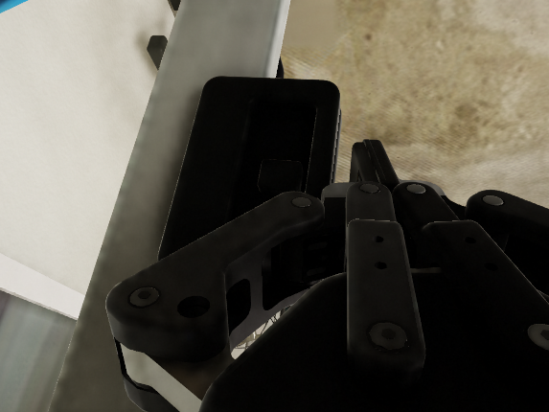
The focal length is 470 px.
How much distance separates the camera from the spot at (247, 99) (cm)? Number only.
18

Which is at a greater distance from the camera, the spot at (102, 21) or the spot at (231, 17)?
spot at (102, 21)

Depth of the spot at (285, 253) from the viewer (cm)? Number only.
12

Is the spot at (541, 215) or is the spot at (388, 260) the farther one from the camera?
spot at (541, 215)

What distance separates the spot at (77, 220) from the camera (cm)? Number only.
116

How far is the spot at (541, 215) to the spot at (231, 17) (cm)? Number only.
16

